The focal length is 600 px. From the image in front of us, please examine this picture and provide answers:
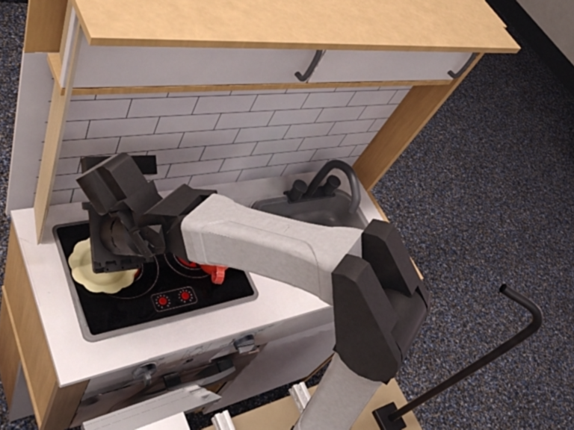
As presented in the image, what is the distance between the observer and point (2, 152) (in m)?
1.544

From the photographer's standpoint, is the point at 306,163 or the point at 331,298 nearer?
the point at 331,298

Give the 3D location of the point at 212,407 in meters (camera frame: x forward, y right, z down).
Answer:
(1.299, -0.162, 0.420)

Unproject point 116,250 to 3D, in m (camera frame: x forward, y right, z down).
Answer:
(0.735, -0.210, 0.044)

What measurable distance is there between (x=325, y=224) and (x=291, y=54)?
0.493 m

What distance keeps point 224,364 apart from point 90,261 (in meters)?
0.272

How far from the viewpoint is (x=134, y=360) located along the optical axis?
813 mm

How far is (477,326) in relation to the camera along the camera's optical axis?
1883mm

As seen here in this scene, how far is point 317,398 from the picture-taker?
67.0cm

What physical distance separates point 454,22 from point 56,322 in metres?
0.693

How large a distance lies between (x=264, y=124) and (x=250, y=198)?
160mm

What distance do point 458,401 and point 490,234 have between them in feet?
2.383

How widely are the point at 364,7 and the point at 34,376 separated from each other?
2.394 ft

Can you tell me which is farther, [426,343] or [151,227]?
[426,343]

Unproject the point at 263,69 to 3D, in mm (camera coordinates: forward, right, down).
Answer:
(762, -30, -186)

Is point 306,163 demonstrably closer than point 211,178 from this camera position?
No

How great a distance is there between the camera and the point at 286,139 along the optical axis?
1038 millimetres

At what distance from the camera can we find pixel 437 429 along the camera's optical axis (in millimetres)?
1595

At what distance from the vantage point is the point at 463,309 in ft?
6.240

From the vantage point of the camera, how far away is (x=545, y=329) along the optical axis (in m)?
2.006

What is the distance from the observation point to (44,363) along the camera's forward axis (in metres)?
0.843

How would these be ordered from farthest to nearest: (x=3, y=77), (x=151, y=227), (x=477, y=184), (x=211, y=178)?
(x=477, y=184)
(x=3, y=77)
(x=211, y=178)
(x=151, y=227)

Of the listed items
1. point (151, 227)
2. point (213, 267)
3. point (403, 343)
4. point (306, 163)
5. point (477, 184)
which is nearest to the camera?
point (403, 343)
